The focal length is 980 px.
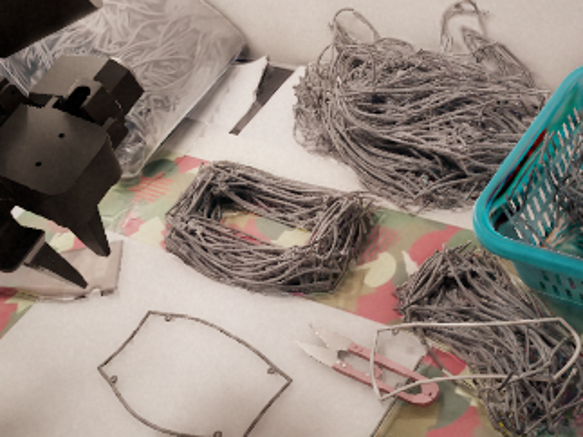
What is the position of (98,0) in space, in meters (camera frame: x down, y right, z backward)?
(-0.110, -0.097, -0.507)

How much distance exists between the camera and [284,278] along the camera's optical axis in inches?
27.86

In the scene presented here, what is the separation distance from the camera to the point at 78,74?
1.941ft

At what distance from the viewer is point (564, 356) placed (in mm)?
600

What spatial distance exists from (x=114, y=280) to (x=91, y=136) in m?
0.256

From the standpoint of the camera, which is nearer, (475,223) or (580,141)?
(475,223)

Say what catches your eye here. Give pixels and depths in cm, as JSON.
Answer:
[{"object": "pink snips", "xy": [327, 356], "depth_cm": 65.3}]

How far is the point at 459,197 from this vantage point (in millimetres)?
726

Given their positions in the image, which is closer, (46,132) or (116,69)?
(46,132)

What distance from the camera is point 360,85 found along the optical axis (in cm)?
77.9

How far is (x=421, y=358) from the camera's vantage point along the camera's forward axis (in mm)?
632

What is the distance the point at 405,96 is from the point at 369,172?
6.6 centimetres

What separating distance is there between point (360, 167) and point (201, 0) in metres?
0.254

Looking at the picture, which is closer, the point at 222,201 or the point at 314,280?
the point at 314,280

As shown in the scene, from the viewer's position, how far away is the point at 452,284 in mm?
668

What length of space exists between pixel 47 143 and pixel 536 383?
1.033 ft

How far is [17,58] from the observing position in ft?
2.682

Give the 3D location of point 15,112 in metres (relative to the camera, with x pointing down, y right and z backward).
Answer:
(-0.056, -0.145, -0.530)
